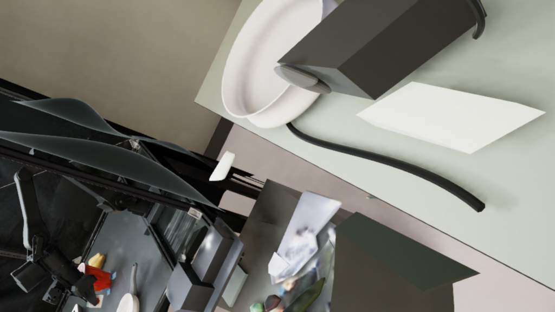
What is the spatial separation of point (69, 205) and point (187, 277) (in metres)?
1.019

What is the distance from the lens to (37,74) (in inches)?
84.52

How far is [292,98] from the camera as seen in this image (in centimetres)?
54.2

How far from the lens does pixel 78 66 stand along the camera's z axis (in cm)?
223.3

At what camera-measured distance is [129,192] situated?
1009 millimetres

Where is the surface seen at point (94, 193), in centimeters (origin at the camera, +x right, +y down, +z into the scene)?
(-57.0, 11.7, 127.4)

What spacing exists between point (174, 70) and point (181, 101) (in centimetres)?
19.6

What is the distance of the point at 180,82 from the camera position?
8.335ft

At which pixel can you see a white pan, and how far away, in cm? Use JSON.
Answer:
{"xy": [127, 300], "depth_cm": 128.2}

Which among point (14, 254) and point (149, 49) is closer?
point (14, 254)

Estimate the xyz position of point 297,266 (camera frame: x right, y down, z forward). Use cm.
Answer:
(5.0, 28.0, 103.5)

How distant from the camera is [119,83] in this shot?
93.02 inches

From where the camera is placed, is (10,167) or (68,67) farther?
(68,67)

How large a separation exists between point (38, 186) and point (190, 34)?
4.236 ft

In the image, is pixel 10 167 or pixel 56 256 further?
pixel 10 167

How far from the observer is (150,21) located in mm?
2354

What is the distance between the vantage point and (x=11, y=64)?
207.8cm

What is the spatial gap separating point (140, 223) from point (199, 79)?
1.395 metres
